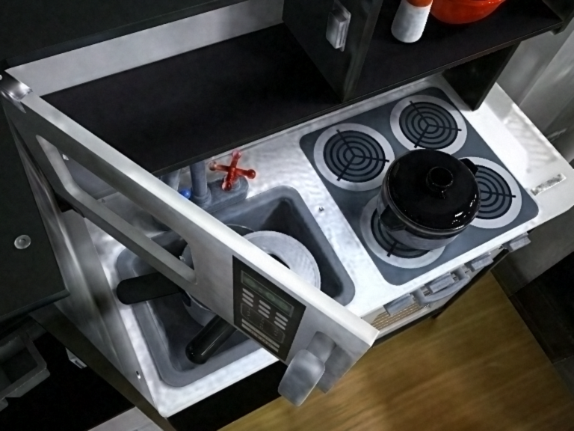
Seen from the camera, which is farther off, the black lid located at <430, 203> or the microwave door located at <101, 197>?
the black lid

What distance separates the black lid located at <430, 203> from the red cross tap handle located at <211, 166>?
27 centimetres

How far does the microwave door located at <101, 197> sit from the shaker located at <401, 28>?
36 centimetres

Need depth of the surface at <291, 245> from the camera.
65 centimetres

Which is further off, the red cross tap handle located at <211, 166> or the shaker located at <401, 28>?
the red cross tap handle

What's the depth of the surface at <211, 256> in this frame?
30 centimetres

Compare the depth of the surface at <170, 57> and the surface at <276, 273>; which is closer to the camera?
the surface at <276, 273>

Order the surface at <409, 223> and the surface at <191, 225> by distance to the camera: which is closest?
the surface at <191, 225>

